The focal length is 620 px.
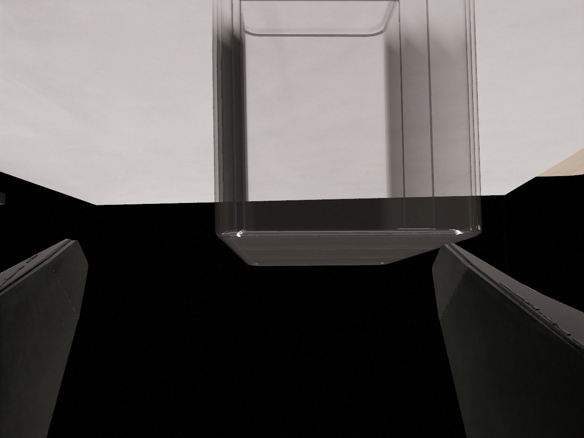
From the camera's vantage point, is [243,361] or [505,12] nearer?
[505,12]

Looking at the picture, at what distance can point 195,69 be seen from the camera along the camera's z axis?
313 millimetres

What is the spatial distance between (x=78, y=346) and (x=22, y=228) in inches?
13.09

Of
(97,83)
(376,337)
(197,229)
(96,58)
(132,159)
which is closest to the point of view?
(96,58)

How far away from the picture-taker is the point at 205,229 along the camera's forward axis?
4.976 ft

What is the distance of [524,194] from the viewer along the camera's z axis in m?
1.429

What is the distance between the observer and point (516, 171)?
585 mm

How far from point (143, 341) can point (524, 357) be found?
144.2 cm

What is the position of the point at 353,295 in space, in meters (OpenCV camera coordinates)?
(0.140, 0.175, 1.418)

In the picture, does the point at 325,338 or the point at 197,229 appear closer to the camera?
the point at 325,338

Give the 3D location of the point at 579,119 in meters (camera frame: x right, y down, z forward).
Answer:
(0.191, -0.066, 0.412)

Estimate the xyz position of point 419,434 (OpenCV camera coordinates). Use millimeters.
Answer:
(269, 456, 1315)

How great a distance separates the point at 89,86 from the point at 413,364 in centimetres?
113.5

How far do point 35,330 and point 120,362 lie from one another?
4.664 ft

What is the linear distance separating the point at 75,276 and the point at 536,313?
10.0 cm

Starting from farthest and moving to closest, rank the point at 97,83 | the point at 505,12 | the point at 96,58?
the point at 97,83
the point at 96,58
the point at 505,12

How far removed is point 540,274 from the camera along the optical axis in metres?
1.389

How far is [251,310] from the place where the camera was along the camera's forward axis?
145.7 cm

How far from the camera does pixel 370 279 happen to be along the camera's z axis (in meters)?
1.406

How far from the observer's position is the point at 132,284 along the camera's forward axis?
58.95 inches

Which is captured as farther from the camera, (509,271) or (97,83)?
(509,271)

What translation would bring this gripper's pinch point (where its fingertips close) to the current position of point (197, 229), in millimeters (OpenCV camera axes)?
(-223, 21, 1368)

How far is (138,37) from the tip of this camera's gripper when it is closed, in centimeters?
16.3

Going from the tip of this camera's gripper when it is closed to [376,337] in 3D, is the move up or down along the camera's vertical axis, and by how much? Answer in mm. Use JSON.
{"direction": "down", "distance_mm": 261}

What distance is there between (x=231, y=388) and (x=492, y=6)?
1.300 m

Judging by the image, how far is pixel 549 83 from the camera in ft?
1.114

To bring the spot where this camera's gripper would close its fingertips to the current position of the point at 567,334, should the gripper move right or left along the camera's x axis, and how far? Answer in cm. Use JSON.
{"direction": "right", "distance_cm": 4.9}
